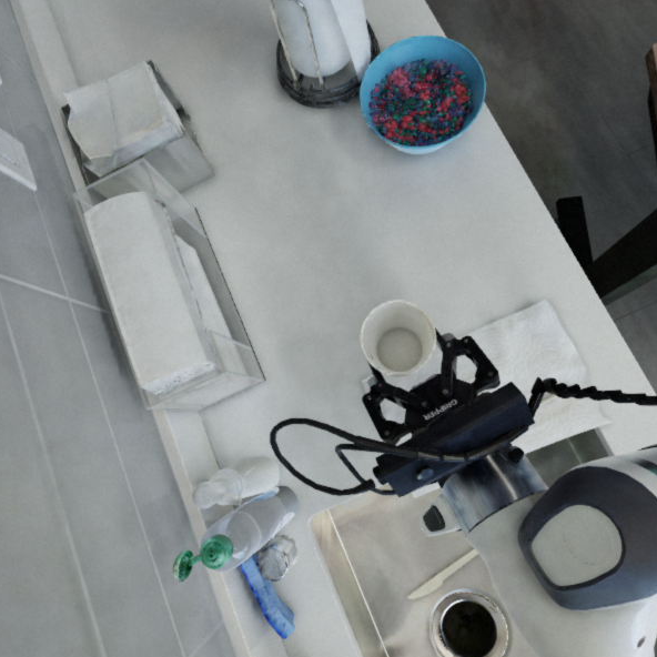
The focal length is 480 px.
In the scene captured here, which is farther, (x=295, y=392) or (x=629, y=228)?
(x=629, y=228)

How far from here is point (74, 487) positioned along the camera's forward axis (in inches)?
16.69

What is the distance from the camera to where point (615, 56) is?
160.8 centimetres

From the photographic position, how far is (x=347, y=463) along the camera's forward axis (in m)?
0.44

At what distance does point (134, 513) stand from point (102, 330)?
229mm

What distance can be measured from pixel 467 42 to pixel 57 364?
1.78m

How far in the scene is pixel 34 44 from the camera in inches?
29.59

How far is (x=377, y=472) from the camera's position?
40.3 cm

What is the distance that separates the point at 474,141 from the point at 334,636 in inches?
28.82

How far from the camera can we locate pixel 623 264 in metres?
1.05

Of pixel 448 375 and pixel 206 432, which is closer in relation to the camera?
pixel 448 375

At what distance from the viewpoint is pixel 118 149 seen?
67.1cm

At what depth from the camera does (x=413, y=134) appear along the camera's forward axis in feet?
2.33

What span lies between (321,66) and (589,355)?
56.5cm

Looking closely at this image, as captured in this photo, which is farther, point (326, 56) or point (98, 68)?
point (98, 68)

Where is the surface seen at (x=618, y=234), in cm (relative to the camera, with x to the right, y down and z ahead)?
(91.7, -29.6, 150.3)

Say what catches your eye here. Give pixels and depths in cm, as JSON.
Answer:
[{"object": "white patterned paper cup", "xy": [396, 331], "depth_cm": 63.6}, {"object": "blue bowl", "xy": [457, 54], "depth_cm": 69.2}]

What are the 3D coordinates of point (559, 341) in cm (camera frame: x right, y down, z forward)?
(31.4, 1.7, 64.3)
